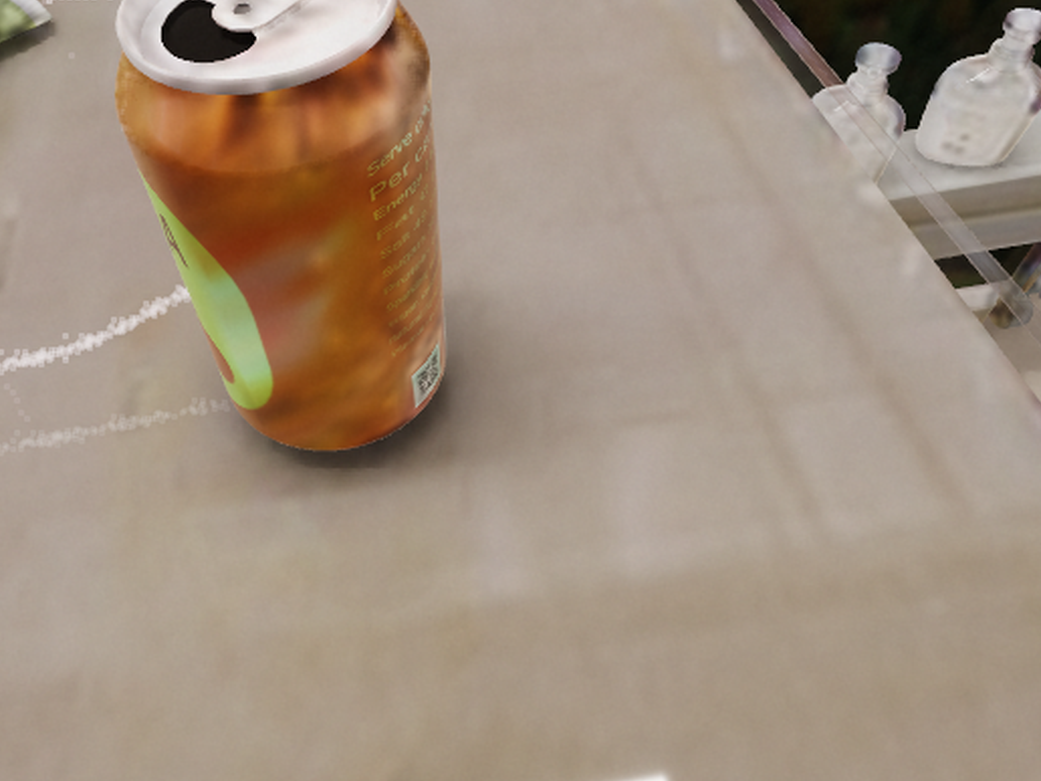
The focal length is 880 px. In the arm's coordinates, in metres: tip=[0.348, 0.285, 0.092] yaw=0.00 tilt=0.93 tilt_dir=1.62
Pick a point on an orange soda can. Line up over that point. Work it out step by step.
Orange soda can: pixel (243, 67)
Where the gripper would land: (479, 752)
Offset right in the image ≈ -0.038 m
Offset up in the image ≈ 0.093 m
Image right, in the arm's axes = (cos(yaw), sin(yaw)) = (cos(0.00), sin(0.00)) = (1.000, 0.000)
Image up, in the arm's axes = (-sin(yaw), cos(yaw)) = (0.000, 1.000)
Move = offset right × image right + offset up × image up = -0.038 × (1.000, 0.000) + 0.093 × (0.000, 1.000) = (-0.038, 0.093) m
Target = tip + move = (0.348, 0.285) + (-0.038, 0.093) = (0.310, 0.378) m
Distance to move = √((-0.038)² + 0.093²) = 0.100 m
Lined up already (within 0.02 m)? 0.100 ≥ 0.02, so no
